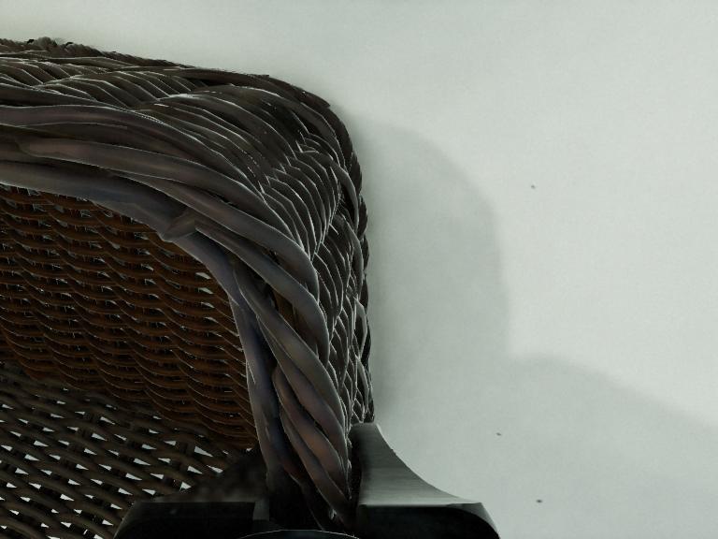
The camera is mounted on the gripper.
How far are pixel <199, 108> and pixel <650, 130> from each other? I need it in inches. approx. 4.0 in
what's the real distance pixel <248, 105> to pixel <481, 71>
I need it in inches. approx. 2.2 in
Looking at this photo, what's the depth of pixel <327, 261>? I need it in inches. approx. 7.5 in
